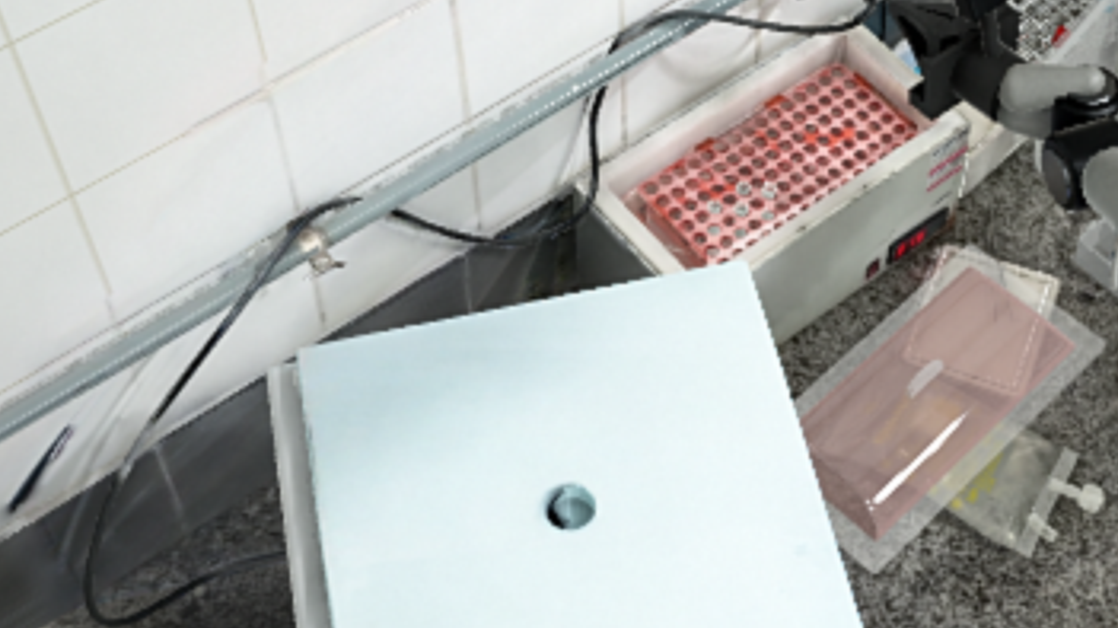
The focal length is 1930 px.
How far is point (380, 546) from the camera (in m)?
1.315
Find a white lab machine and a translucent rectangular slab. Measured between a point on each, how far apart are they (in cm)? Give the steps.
White lab machine: at (641, 594), depth: about 129.9 cm
Translucent rectangular slab: at (867, 451), depth: about 168.5 cm
Difference across the image: about 17.5 cm
Depth difference = 168.5 - 129.9 = 38.6 cm
Distance = sqrt(difference across the image^2 + depth difference^2) = sqrt(17.5^2 + 38.6^2) = 42.4 cm
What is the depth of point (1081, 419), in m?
1.769
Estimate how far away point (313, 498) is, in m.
1.365
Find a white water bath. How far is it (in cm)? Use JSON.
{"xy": [791, 256], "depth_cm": 170.1}
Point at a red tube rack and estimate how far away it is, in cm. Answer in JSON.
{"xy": [657, 211], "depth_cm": 172.9}
